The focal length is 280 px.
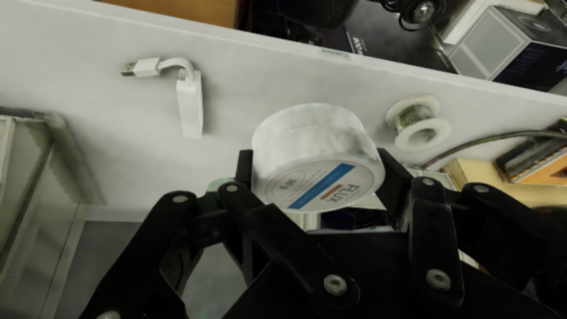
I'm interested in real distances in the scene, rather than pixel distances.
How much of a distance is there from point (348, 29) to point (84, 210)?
49.1 cm

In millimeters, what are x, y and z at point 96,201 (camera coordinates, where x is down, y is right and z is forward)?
(63, -281, 422)

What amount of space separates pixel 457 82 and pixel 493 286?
25.3cm

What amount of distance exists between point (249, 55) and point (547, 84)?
522mm

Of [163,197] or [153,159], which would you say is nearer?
[163,197]

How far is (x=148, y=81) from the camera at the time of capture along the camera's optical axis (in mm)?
245

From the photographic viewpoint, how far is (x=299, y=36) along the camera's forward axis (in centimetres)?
43.5

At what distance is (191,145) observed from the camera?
327 millimetres

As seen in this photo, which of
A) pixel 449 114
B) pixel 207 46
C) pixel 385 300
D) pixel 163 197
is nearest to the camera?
pixel 385 300

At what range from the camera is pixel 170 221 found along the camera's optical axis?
0.089 meters

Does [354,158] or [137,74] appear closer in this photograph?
[354,158]

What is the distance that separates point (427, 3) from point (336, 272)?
520mm

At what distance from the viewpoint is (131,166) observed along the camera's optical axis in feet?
1.167

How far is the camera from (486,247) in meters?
0.104

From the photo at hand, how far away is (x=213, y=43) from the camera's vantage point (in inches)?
8.56

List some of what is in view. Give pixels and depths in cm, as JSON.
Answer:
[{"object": "white usb adapter", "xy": [188, 85], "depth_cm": 22.3}, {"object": "solder wire spool", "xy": [411, 130], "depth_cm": 27.1}]

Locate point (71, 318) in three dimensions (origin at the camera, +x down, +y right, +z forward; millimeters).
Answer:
(235, -314, 416)

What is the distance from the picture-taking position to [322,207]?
0.523 ft
